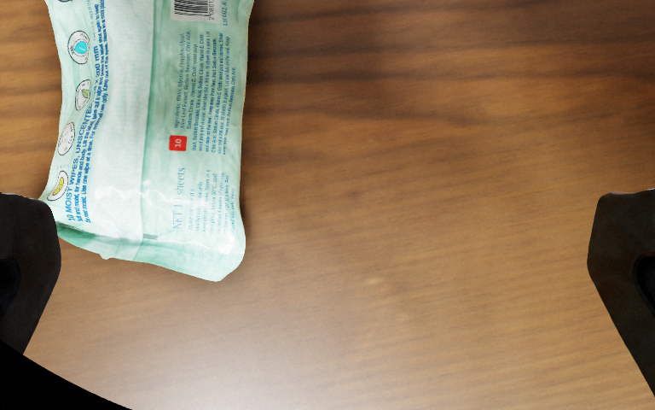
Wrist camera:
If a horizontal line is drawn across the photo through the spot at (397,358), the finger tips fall above it.
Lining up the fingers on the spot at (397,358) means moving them 1.1 inches right and 3.3 inches down.
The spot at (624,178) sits 6.6 inches from the gripper's fingertips.
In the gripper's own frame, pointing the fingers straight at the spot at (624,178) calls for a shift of 4.9 inches right and 0.8 inches down.
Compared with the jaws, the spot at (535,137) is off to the right.
